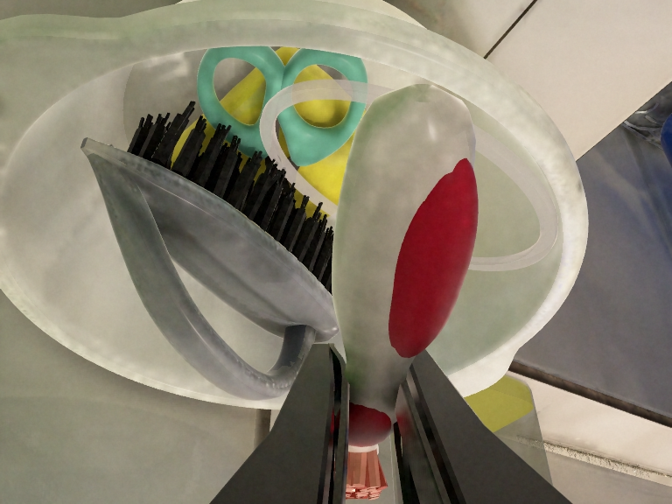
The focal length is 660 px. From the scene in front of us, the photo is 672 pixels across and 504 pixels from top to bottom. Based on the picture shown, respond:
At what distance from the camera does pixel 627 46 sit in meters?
0.250

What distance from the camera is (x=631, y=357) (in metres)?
0.536

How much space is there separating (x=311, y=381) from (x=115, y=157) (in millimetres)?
136

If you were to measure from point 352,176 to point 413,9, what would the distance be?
0.196 meters

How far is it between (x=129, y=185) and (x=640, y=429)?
1.502 feet

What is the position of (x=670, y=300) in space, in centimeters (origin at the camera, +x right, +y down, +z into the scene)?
(31.7, 4.6, 62.1)

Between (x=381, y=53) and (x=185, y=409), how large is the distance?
212 millimetres

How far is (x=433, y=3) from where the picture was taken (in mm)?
237

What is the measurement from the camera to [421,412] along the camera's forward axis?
0.099 meters

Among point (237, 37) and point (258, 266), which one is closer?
point (237, 37)

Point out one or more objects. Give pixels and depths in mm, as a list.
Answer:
- grey scrub brush (188,213): 229 mm
- translucent curved strip (506,157): 186 mm

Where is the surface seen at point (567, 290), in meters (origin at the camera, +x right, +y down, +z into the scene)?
(0.083, 0.014, 0.236)

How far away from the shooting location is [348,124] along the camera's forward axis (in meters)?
0.241

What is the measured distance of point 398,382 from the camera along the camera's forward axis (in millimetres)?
103

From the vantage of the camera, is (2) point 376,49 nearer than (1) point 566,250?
Yes

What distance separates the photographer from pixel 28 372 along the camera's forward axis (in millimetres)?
279

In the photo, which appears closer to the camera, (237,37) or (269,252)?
(237,37)

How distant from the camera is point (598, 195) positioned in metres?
0.653
